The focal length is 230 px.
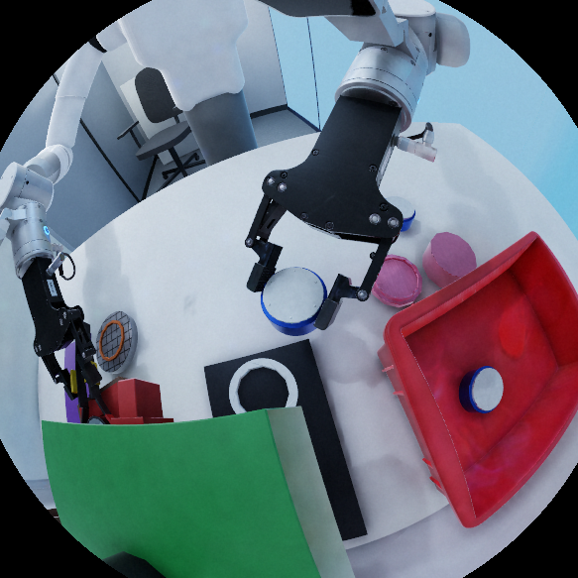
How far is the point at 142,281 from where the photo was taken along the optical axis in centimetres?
27.7

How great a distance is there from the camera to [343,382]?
0.184 m

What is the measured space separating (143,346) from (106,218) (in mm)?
1492

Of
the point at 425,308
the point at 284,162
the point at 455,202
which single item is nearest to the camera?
the point at 425,308

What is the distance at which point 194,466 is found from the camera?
1.09 inches

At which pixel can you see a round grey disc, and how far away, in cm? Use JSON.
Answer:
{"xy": [124, 345], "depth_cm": 22.1}

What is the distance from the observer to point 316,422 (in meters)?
0.161

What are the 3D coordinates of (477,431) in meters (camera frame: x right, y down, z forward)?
(0.178, 0.134, 0.129)

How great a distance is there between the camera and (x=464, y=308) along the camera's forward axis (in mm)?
187

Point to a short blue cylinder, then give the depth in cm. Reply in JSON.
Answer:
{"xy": [280, 296], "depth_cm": 14.3}

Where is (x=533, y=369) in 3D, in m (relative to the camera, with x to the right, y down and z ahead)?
(0.279, 0.089, 0.135)

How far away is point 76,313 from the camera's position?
154mm

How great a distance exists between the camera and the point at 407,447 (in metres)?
0.145

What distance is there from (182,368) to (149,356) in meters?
0.054

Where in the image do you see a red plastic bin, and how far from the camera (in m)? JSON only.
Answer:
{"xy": [490, 314], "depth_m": 0.177}

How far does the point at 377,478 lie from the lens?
0.137 m

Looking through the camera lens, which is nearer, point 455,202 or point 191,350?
point 191,350

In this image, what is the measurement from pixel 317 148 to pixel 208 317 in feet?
0.636

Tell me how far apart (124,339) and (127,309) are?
5.3cm

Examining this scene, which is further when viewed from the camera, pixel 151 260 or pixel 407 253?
pixel 151 260
